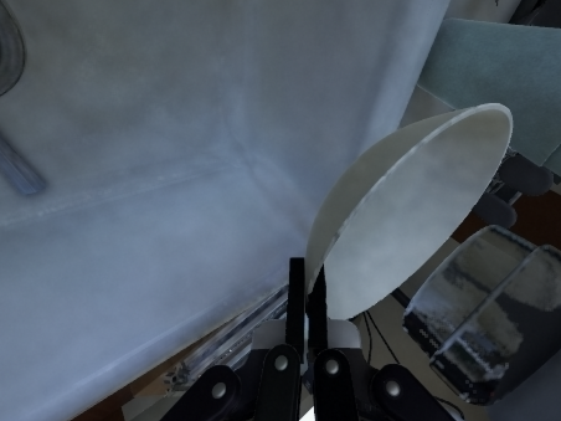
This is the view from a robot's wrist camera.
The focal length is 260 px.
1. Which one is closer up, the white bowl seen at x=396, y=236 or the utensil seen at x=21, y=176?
the white bowl
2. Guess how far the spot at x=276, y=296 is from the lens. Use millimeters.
554 mm.
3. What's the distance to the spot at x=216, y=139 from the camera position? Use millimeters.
370 mm from the camera.
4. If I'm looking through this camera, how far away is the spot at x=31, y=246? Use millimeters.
294 mm, roughly.
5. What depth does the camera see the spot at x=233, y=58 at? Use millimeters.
Around 306 mm.
